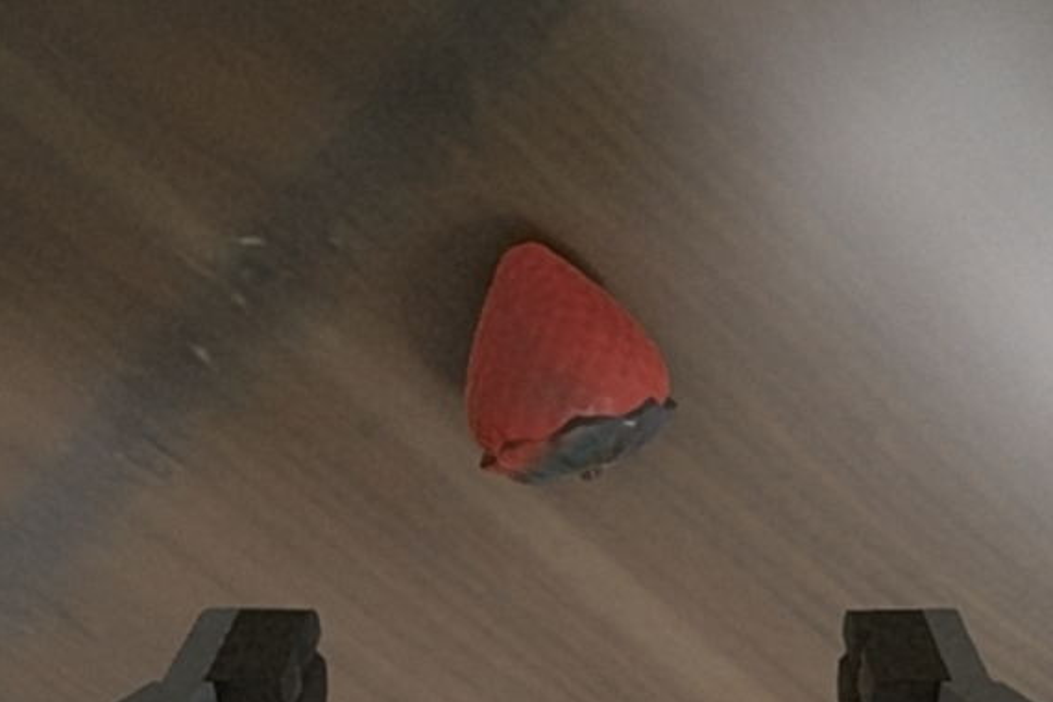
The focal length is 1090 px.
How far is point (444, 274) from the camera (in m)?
0.241
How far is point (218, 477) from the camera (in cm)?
26.3
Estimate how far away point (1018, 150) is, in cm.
23.0
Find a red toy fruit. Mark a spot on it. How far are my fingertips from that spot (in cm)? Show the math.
Where the fingertips would meet: at (582, 641), depth ~ 15.3 cm
Red toy fruit: at (542, 338), depth ~ 21.2 cm
Forward = object depth - fingertip depth = 21.2 - 15.3 = 5.9 cm
Right of the fingertips ~ -1.0 cm
Down from the fingertips ~ -4.7 cm
Total distance = sqrt(forward**2 + right**2 + down**2) = sqrt(5.9**2 + (-1.0)**2 + (-4.7)**2) = 7.6 cm
